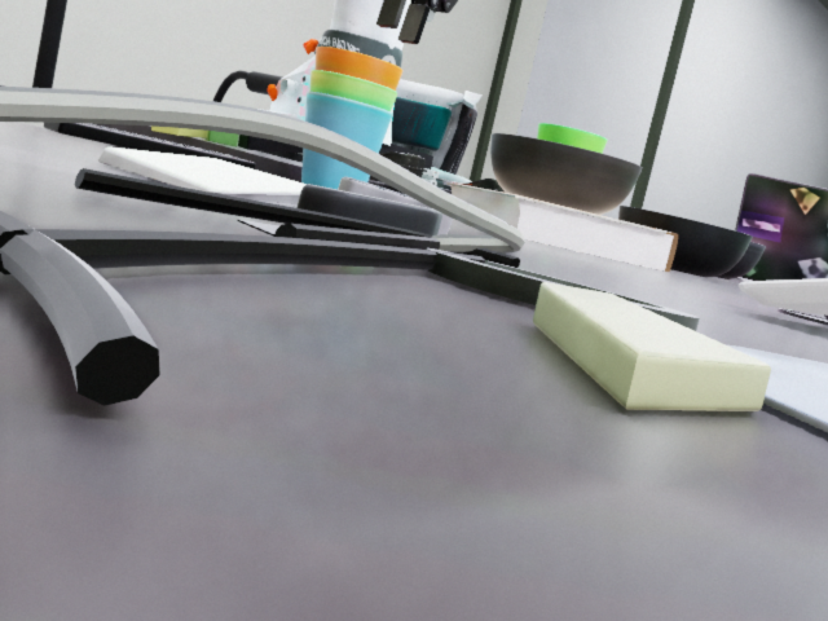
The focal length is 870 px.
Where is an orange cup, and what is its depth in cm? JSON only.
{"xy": [326, 57], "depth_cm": 75.4}
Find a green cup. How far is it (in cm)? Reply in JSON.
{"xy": [377, 93], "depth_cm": 76.1}
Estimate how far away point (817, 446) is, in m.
0.126
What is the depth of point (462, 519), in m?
0.063
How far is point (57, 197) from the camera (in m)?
0.218
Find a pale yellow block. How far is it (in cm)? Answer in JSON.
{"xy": [628, 347], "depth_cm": 12.0}
